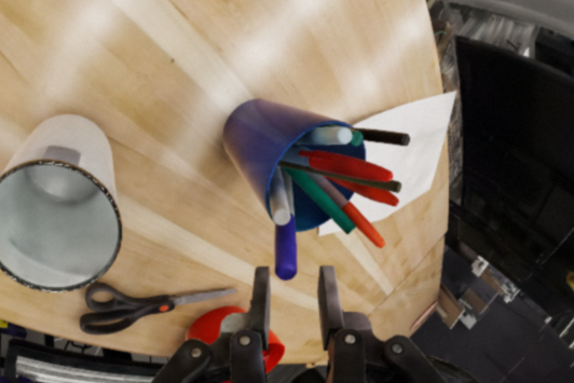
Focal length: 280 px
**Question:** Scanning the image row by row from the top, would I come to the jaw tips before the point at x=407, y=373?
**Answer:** yes

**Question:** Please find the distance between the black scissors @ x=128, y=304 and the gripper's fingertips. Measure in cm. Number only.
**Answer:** 21.1

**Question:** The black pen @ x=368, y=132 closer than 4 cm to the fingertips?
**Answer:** no

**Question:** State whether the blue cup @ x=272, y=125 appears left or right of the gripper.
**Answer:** left

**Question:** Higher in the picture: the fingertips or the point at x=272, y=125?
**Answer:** the point at x=272, y=125

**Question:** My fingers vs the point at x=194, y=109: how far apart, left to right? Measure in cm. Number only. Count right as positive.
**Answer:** -7.5

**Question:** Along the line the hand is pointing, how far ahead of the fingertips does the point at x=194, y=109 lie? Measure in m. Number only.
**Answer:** 0.114

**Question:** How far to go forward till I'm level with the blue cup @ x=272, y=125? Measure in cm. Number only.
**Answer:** 7.3

